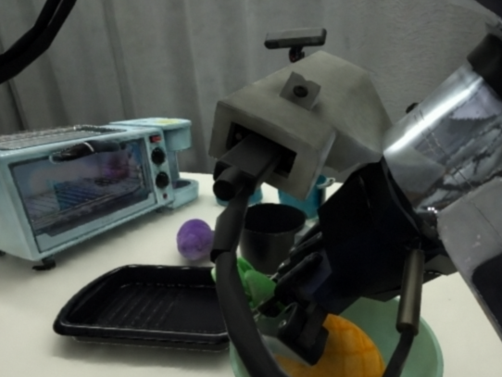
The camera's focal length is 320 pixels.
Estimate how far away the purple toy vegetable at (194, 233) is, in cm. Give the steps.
Physical span ≈ 7.3 cm
Edges: (190, 259), (198, 218)
Span in the image = √((198 − 190)² + (259 − 218)²) = 42 px
Depth = focal length × physical span / span in the image = 320 × 7.3 / 42 = 55.6 cm
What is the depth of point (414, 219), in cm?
14.8
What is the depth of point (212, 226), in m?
0.710
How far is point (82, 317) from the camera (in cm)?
42.4
